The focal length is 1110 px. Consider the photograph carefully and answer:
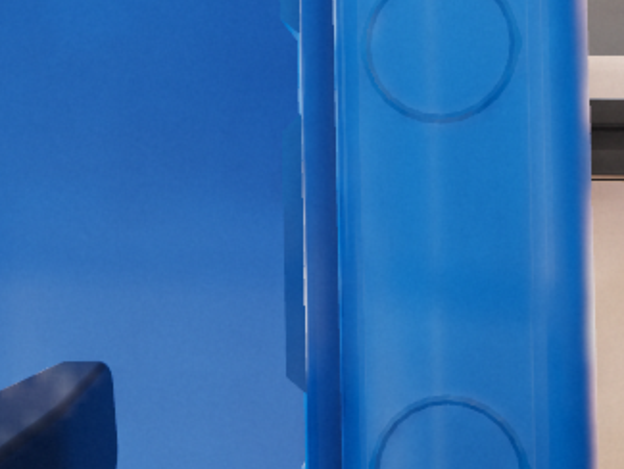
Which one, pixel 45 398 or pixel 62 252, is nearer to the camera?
pixel 45 398

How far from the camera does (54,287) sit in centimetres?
30.1

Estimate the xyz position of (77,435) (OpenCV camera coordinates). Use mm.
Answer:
(-18, 16, 90)

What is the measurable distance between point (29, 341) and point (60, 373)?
0.706 feet

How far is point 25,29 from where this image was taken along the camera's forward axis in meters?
0.301

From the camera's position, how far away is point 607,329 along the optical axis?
29.1 cm

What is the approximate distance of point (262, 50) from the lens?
28.7 centimetres

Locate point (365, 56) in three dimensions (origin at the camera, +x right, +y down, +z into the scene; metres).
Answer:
(0.004, -0.013, 0.078)

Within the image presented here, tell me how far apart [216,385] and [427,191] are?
22.1 centimetres

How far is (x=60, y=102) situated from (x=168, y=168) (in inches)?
1.37

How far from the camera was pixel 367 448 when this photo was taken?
79 millimetres

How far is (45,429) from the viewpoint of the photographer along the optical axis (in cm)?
8.3

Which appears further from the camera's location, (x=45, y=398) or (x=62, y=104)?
(x=62, y=104)

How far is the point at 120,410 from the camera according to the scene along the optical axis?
0.298 m

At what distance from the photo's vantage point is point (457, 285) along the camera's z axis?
7.8 cm

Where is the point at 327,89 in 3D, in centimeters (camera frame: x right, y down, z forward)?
(0.1, -1.2, 9.2)

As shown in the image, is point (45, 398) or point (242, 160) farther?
point (242, 160)

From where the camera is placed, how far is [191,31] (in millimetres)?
291

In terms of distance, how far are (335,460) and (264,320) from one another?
0.197 m
